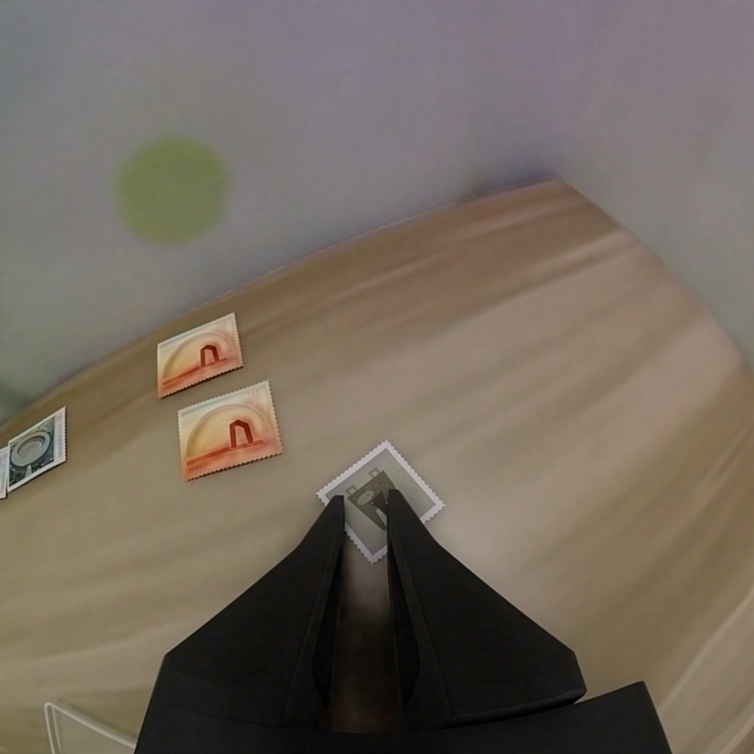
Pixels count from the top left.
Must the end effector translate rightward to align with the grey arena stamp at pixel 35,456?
No
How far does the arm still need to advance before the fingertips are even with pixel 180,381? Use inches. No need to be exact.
Something like 2 in.
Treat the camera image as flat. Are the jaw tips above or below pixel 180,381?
In the camera image, the jaw tips are below pixel 180,381.
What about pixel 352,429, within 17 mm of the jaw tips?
No
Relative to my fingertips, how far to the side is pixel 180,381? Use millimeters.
Approximately 78 mm to the left.
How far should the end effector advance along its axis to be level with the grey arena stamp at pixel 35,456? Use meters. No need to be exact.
Still 0.02 m.
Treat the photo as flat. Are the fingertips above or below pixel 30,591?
The fingertips appear above pixel 30,591 in the photo.
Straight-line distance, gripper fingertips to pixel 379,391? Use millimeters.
43 mm in a straight line.
